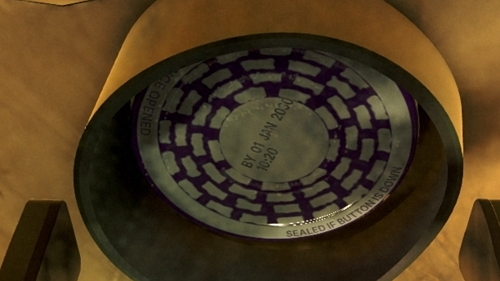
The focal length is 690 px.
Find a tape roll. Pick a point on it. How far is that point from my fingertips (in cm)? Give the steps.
Where the fingertips would meet: pixel (273, 191), depth ≈ 14.9 cm
Tape roll: pixel (126, 238), depth ≈ 16.1 cm
Ahead = object depth - fingertip depth = 16.1 - 14.9 = 1.2 cm
Right of the fingertips ≈ -3.4 cm
Down from the fingertips ≈ 1.2 cm
Straight-line distance = sqrt(ahead^2 + right^2 + down^2) = sqrt(1.2^2 + (-3.4)^2 + 1.2^2) = 3.8 cm
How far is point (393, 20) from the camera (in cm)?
13.8
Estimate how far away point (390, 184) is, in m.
0.16
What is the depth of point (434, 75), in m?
0.14
